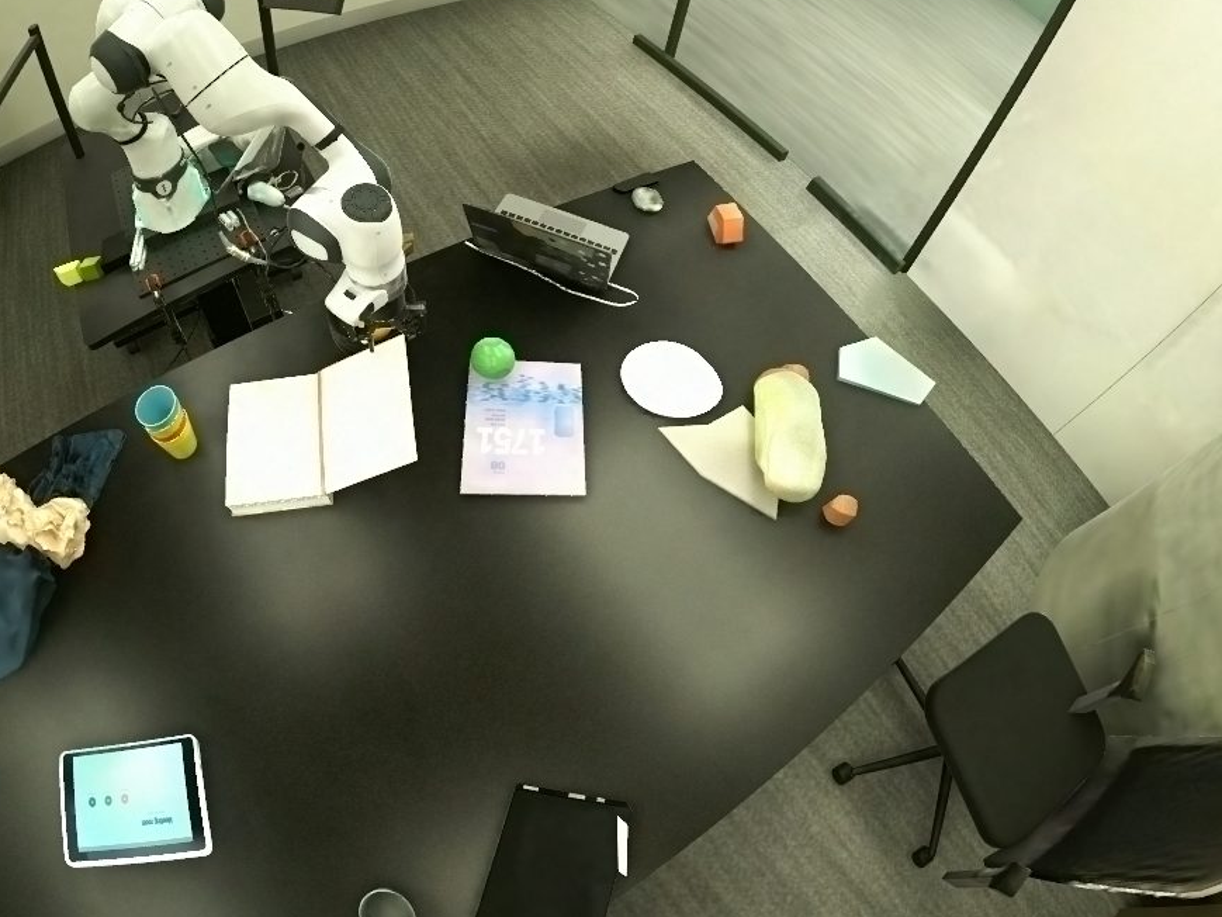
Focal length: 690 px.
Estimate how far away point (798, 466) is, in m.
1.19
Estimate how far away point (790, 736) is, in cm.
102.4
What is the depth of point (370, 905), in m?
0.77
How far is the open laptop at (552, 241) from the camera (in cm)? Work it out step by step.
Physical span ≈ 31.1 cm
Endpoints: (464, 210), (616, 264)
Span in pixels = √((616 − 464)² + (264 − 210)²) = 161 px
Depth = focal length × physical span / span in pixels = 690 × 31.1 / 161 = 133.3 cm
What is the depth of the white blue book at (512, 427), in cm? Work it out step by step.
Physical span ≈ 21.2 cm
Endpoints: (464, 426), (583, 430)
Span in pixels = √((583 − 464)² + (430 − 426)²) = 119 px
Depth = focal length × physical span / span in pixels = 690 × 21.2 / 119 = 122.9 cm
